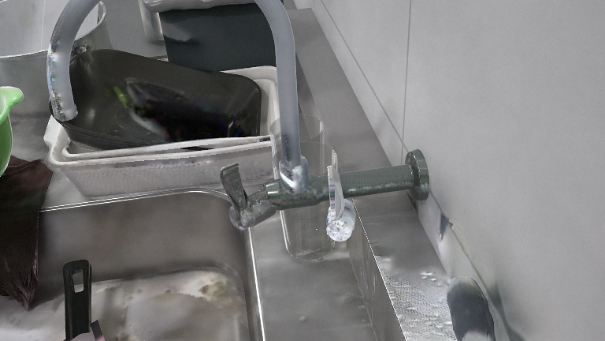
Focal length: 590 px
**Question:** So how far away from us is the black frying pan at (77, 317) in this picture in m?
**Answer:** About 0.756m

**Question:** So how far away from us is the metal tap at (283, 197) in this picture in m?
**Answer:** About 0.577m

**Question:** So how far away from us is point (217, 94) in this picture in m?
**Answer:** About 0.941m

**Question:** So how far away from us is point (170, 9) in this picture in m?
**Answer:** About 0.916m

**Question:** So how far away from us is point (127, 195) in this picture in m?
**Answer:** About 0.839m

